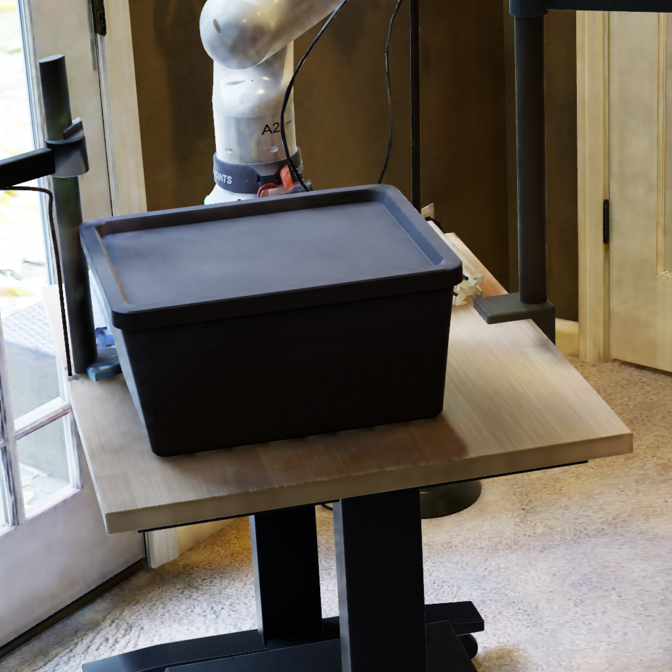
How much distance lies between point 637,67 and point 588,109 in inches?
5.66

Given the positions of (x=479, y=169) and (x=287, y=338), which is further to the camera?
(x=479, y=169)

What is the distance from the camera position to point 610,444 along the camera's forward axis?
2.311 meters

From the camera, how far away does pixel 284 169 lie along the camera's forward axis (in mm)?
2680

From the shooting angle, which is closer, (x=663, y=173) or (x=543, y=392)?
(x=543, y=392)

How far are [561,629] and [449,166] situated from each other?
1140mm

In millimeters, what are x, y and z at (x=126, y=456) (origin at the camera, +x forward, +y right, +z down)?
(2321, -243, 140)

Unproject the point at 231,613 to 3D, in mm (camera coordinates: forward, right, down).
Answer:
(3373, -177, 469)

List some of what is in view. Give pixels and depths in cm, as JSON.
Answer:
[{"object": "floor lamp", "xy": [415, 104], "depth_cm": 343.0}, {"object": "storage box lid", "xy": [242, 238], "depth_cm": 245.4}]

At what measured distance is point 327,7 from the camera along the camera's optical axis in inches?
102.60

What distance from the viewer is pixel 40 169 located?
2.414 metres

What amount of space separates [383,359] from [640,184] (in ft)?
6.041

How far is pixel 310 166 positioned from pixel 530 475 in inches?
28.37

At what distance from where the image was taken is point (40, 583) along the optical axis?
331.0cm

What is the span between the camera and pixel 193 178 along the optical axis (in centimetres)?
341.1

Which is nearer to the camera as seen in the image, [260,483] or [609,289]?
[260,483]

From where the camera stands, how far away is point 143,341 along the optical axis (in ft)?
7.327

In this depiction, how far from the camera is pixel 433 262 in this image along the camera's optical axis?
233.4 cm
